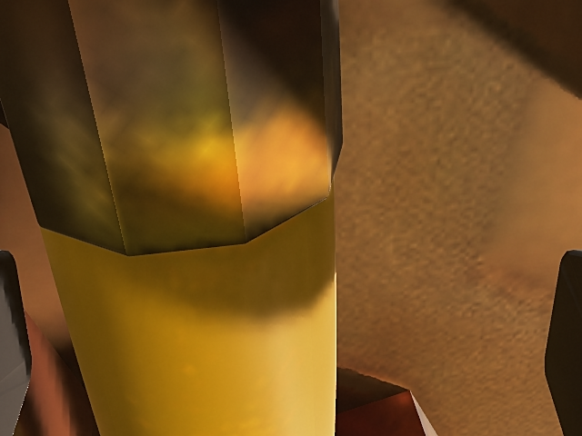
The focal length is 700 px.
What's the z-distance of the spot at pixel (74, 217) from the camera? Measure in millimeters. 54
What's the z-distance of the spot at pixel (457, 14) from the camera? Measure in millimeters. 105
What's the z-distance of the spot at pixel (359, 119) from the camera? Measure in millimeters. 112
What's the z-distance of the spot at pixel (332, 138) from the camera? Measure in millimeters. 60
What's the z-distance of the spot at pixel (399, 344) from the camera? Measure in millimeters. 141
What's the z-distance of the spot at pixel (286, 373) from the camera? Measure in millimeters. 66
